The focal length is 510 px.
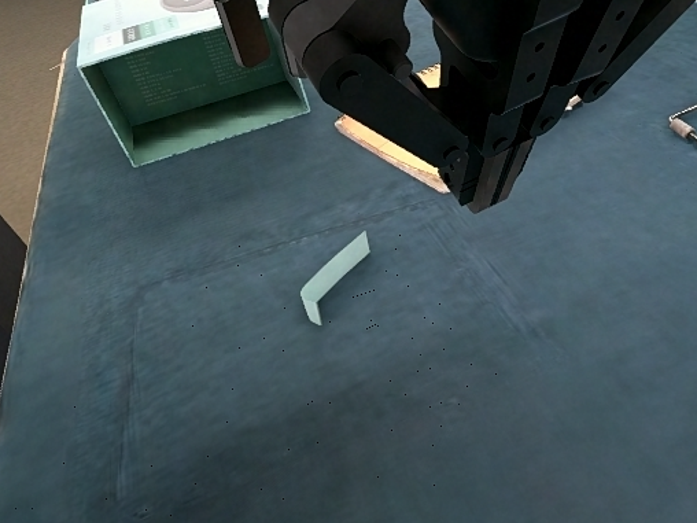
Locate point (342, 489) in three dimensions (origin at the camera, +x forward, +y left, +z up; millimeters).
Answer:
(238, 2, -104)

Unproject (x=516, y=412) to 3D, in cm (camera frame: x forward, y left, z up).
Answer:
(24.5, -8.3, -7.4)

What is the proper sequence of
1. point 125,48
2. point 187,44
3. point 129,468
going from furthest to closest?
point 187,44
point 125,48
point 129,468

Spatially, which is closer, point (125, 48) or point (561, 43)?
point (561, 43)

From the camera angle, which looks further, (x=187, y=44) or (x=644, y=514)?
(x=187, y=44)

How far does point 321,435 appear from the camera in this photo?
0.259 m

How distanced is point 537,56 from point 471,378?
188 mm

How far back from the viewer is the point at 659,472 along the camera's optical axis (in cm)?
21.2

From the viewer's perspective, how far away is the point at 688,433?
0.220m

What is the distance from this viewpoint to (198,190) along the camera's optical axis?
0.437 metres

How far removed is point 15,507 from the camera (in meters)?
0.268

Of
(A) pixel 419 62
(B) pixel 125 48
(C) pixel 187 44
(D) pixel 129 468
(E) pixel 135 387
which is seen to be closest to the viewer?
(D) pixel 129 468

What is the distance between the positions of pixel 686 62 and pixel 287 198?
1.283 ft

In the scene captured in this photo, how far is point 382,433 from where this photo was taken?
25.3 cm

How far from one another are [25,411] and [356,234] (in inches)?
8.50

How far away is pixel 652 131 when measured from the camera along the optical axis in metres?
0.383

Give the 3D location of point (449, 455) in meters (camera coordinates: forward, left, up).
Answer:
(0.238, -0.048, -0.091)

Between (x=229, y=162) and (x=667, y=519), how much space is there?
0.398m

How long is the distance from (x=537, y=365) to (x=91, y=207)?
0.371 meters

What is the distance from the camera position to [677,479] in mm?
208

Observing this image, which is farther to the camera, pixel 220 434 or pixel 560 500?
pixel 220 434

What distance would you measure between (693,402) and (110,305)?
0.345 metres

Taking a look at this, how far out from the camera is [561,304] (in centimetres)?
28.4
